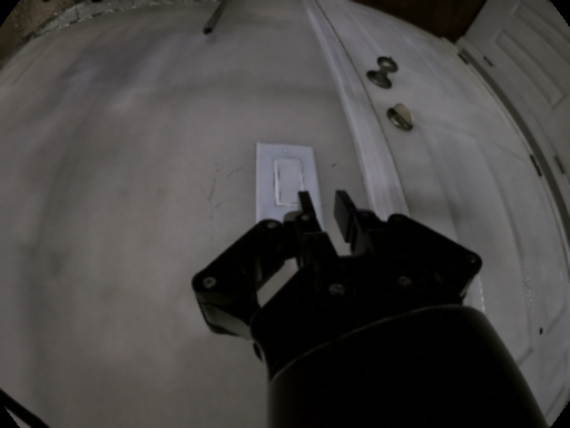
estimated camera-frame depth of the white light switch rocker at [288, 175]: 28 centimeters
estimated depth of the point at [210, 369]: 19 centimeters
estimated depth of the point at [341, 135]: 34 centimeters
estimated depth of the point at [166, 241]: 23 centimeters
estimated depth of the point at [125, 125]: 29 centimeters
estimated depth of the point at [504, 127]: 61 centimeters
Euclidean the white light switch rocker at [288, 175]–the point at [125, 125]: 27 centimeters
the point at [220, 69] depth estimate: 37 centimeters
